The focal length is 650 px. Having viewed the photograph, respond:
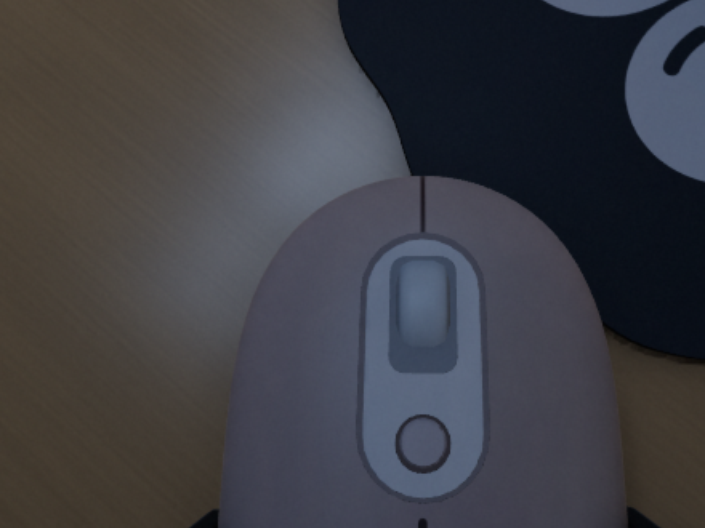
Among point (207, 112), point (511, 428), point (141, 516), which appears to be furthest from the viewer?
point (207, 112)

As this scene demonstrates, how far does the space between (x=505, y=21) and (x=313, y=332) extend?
4.53 inches

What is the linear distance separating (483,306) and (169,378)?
0.10 m

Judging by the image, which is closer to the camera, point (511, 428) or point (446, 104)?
point (511, 428)

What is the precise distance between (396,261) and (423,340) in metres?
0.01

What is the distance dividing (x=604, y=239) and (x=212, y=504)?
11.3 centimetres

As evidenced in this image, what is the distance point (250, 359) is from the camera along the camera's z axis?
99 mm

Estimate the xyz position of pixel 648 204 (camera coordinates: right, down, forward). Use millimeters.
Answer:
(73, -15, 157)

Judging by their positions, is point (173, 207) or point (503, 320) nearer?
point (503, 320)

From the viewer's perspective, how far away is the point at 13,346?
16.7cm

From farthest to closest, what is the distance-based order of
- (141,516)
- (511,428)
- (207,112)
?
(207,112) → (141,516) → (511,428)

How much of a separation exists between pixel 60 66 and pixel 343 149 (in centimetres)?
8.0

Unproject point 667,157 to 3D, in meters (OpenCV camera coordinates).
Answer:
(0.079, -0.027, 0.159)

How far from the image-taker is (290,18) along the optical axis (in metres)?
0.18

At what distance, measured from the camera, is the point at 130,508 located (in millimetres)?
156

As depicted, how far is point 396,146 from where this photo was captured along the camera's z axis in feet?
0.56

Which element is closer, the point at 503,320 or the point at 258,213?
the point at 503,320

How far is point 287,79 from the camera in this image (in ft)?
0.58

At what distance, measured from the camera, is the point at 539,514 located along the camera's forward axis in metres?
0.09

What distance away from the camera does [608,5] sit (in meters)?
0.17

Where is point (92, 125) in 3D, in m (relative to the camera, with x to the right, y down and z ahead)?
(-0.068, -0.036, 0.179)

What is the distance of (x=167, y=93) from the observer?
0.586ft

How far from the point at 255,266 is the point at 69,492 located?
0.07 meters
